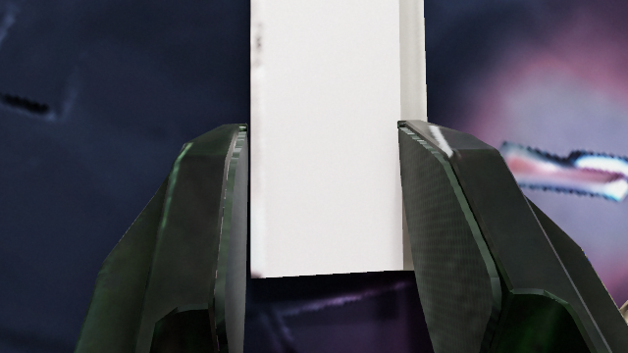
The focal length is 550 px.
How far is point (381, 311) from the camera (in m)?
0.11
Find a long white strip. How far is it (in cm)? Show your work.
Pixel: (336, 220)
Opposite edges: (251, 139), (398, 139)
Apparent size = 398 - 251 = 147 px
Physical size: about 2.7 cm
Depth = focal length * physical size / apparent size = 550 * 2.7 / 147 = 10.1 cm
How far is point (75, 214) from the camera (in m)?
0.11
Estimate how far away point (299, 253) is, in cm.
9.9
